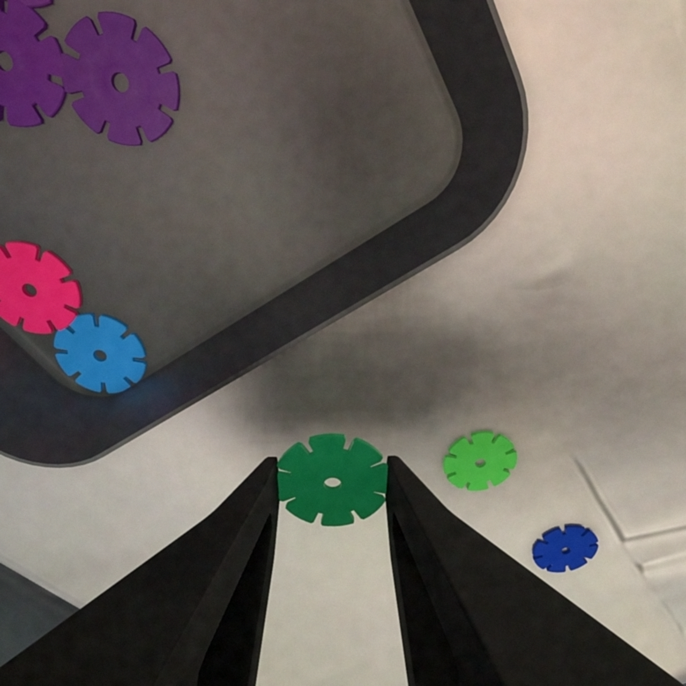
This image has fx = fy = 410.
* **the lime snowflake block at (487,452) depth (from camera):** 18.0cm.
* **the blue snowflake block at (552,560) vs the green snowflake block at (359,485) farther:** The blue snowflake block.
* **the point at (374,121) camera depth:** 12.5cm.
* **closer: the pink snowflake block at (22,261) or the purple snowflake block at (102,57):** The purple snowflake block.
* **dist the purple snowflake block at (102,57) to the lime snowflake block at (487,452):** 19.4cm.
